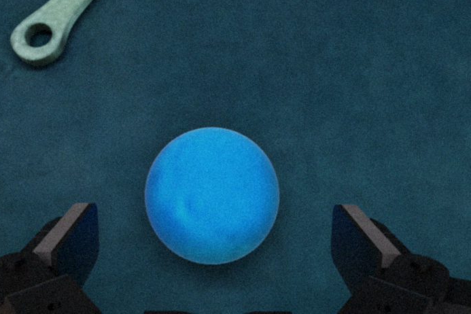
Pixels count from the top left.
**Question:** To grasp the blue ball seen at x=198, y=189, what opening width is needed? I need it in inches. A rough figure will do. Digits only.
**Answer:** 2

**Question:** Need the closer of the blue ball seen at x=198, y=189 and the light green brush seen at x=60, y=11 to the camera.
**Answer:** blue ball

